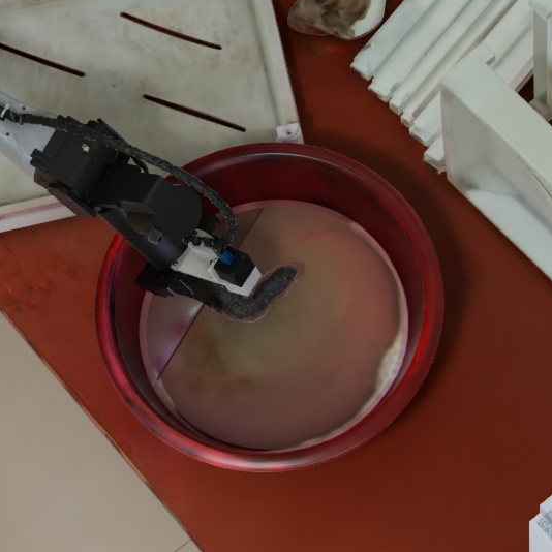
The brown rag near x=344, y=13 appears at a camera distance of 11.3 feet.
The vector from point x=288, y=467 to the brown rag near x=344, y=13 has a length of 1.9 feet.
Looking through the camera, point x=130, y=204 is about 10.3 feet away.
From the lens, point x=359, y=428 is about 10.4 feet away.
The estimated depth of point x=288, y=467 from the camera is 10.4 feet.
